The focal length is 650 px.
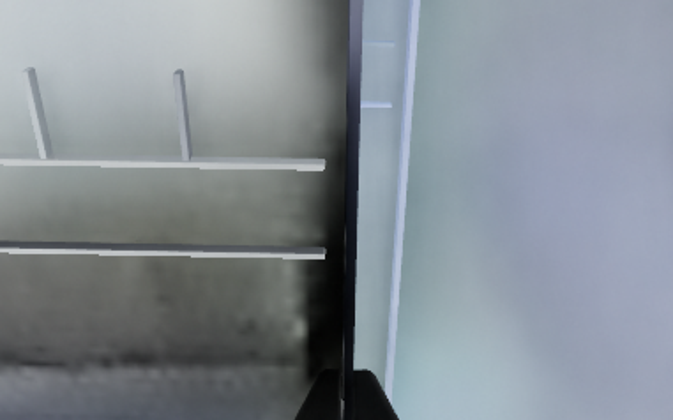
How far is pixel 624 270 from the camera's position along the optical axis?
0.199 meters

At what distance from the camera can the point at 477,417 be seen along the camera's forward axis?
0.767 feet

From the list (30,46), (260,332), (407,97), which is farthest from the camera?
(407,97)

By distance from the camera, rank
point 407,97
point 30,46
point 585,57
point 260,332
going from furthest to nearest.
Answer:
point 585,57
point 407,97
point 260,332
point 30,46

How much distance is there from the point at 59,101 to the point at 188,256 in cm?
2.8

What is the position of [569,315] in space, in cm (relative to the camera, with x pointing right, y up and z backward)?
(7.5, -3.4, -20.9)

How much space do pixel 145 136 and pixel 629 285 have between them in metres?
0.167

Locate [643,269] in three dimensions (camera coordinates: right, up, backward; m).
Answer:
(0.094, -0.018, -0.198)

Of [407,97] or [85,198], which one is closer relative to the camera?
[85,198]

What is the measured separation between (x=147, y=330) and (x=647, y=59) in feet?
0.466

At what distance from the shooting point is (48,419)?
112 millimetres

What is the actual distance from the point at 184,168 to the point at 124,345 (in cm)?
3.4

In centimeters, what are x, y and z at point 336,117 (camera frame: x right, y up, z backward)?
(0.0, 1.2, -8.5)

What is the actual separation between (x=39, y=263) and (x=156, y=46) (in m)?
0.039

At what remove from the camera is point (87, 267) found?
0.318ft

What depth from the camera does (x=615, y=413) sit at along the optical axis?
0.741 feet

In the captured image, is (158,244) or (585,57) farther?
(585,57)

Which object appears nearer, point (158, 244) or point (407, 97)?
point (158, 244)

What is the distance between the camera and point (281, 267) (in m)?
0.096

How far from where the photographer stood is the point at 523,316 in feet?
0.692

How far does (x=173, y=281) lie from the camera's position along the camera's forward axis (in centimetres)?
9.8

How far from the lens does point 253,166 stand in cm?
8.6
